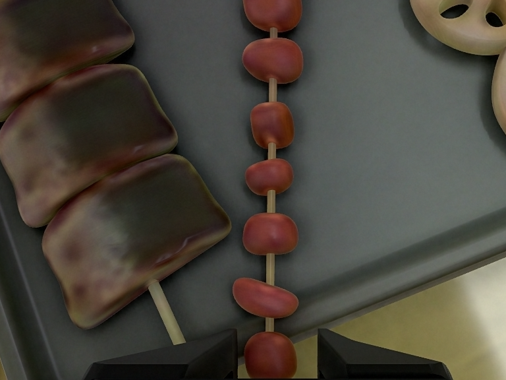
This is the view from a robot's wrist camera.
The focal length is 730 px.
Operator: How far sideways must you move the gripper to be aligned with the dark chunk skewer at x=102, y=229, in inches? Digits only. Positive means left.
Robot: +2.0
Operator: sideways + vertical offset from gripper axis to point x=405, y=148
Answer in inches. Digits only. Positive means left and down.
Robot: -1.6, -2.0
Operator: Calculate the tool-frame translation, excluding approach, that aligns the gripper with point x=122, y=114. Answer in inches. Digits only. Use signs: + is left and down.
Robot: +1.9, -2.5
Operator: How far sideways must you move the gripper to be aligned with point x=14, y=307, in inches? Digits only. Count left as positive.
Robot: +3.2
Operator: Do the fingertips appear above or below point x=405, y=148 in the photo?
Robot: below
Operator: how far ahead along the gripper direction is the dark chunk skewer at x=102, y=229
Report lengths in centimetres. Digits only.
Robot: 1.4
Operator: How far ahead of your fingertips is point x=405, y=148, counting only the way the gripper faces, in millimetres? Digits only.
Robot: 38
